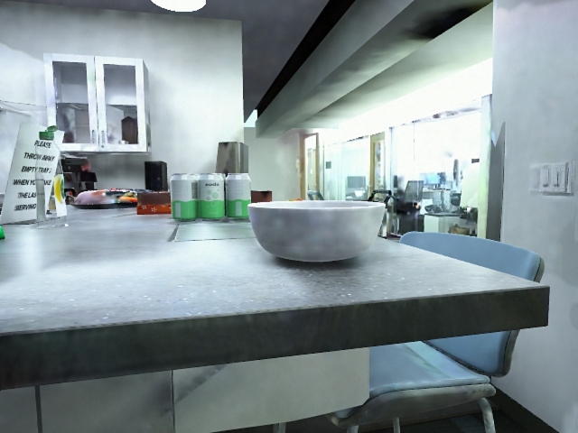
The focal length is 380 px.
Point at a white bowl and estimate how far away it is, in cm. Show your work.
Pixel: (288, 234)
Endpoints: (254, 230), (379, 230)
Span in the image = 379 − 254 = 125 px
True span ≈ 14.5 cm
Distance from the camera = focal length × true span ÷ span in the image = 380 × 14.5 ÷ 125 = 44.1 cm
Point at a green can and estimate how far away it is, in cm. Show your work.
Pixel: (208, 206)
Endpoints: (211, 173), (211, 221)
Span in the image = 221 − 173 = 48 px
True span ≈ 12.0 cm
Distance from the camera = focal length × true span ÷ span in the image = 380 × 12.0 ÷ 48 = 95.0 cm
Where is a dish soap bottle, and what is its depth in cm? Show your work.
Pixel: (51, 190)
Endpoints: (50, 138), (51, 228)
Span in the image = √((51 − 50)² + (228 − 138)²) = 90 px
True span ≈ 20.2 cm
Distance from the camera = focal length × true span ÷ span in the image = 380 × 20.2 ÷ 90 = 85.3 cm
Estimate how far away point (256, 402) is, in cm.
66.4
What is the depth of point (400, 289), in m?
0.332
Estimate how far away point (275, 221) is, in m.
0.408
